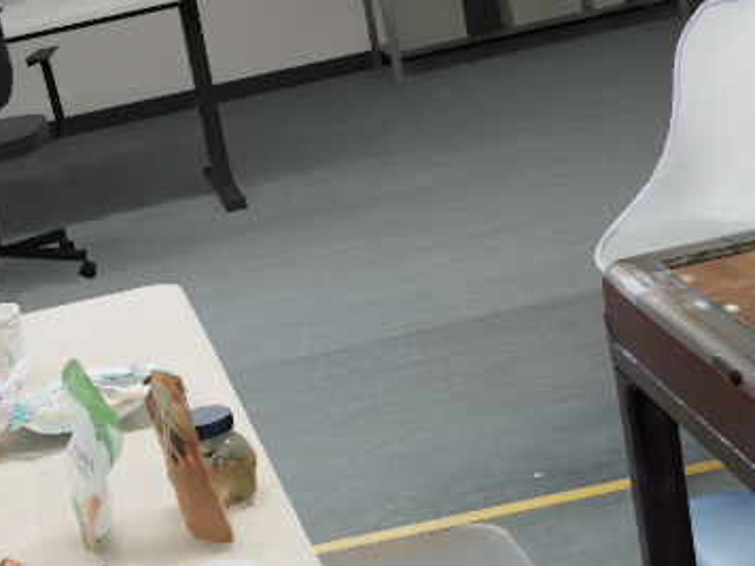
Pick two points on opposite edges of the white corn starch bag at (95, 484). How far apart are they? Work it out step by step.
Real size: about 17.0 cm
Opposite edges: (90, 379), (99, 544)
Apparent size = sqrt((99 - 90)^2 + (544 - 379)^2) = 165 px
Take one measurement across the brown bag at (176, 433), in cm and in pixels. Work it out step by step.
Real size: about 18.5 cm
Opposite edges: (154, 368), (214, 542)
Apparent size = sqrt((214 - 154)^2 + (542 - 368)^2) = 184 px
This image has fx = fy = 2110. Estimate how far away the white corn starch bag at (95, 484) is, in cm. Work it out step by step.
Depth = focal length * real size / apparent size = 2110 * 17.0 / 165 = 217.4 cm
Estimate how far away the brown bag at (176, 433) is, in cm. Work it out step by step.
Depth = focal length * real size / apparent size = 2110 * 18.5 / 184 = 212.1 cm
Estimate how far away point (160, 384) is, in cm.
211.6
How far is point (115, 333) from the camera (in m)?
2.96
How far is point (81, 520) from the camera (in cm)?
219.1
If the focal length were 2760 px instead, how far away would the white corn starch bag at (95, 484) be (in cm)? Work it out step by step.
Depth = focal length * real size / apparent size = 2760 * 17.0 / 165 = 284.4 cm
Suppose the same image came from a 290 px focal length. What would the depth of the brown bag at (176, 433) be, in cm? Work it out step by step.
Depth = focal length * real size / apparent size = 290 * 18.5 / 184 = 29.2 cm
